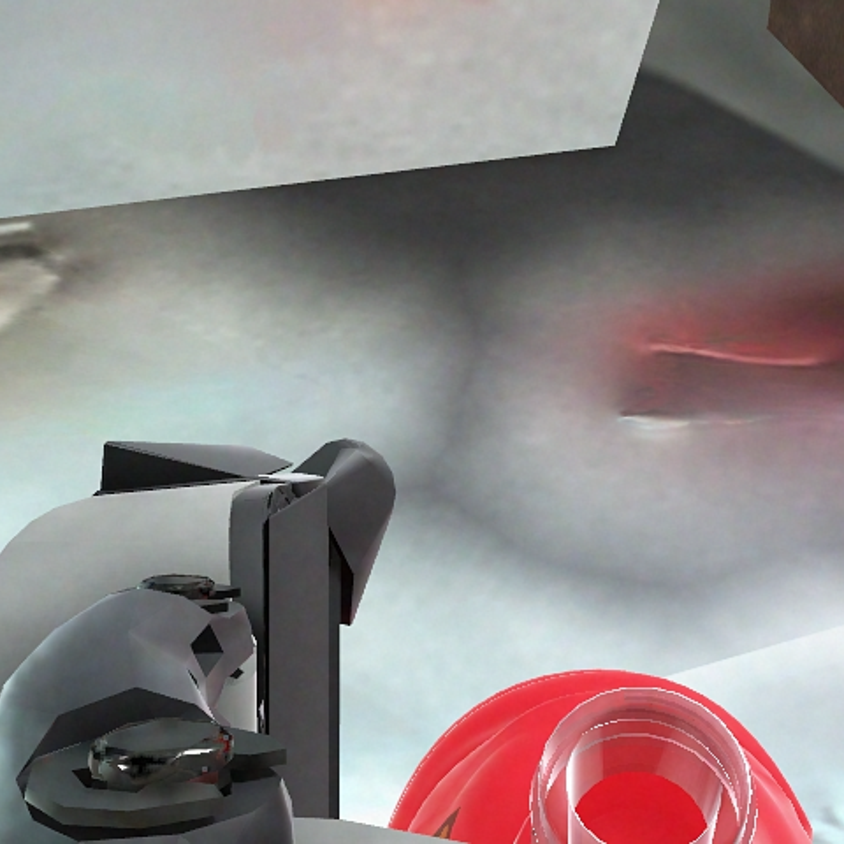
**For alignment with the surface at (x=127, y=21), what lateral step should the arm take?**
From here, 0.18 m left.

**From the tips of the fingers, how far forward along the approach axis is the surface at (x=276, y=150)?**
Estimated 0.36 m.

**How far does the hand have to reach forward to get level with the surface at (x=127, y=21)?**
Approximately 0.30 m.

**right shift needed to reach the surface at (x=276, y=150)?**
no

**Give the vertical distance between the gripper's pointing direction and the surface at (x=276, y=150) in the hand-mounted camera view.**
The surface at (x=276, y=150) is 0.15 m up.

